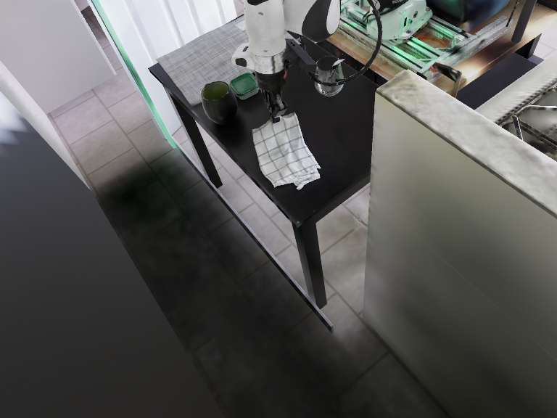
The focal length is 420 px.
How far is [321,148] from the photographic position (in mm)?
1215

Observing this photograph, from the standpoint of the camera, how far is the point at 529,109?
93.0cm

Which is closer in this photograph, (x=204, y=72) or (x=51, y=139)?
(x=204, y=72)

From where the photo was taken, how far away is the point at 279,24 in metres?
0.904

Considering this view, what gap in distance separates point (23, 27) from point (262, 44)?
203.5 centimetres

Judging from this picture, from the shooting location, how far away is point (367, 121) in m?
1.245

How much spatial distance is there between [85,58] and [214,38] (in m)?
1.441

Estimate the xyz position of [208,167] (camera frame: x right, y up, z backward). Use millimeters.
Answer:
(-334, 199, -1997)

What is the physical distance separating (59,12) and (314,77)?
198.6cm

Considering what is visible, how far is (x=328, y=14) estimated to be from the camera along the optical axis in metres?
0.897

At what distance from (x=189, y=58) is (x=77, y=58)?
1.428 meters

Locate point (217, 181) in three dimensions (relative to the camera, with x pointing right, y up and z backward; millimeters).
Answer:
(-308, 140, -2100)

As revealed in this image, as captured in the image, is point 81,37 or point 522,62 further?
point 81,37

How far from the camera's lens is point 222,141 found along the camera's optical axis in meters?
1.291

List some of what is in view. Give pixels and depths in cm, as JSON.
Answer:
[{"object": "white checkered towel", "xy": [277, 152], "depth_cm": 122.3}, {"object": "dark green mug", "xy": [226, 107], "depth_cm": 125.9}]

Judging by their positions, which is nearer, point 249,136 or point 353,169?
point 353,169

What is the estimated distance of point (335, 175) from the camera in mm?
1156

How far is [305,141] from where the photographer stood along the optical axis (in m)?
1.238
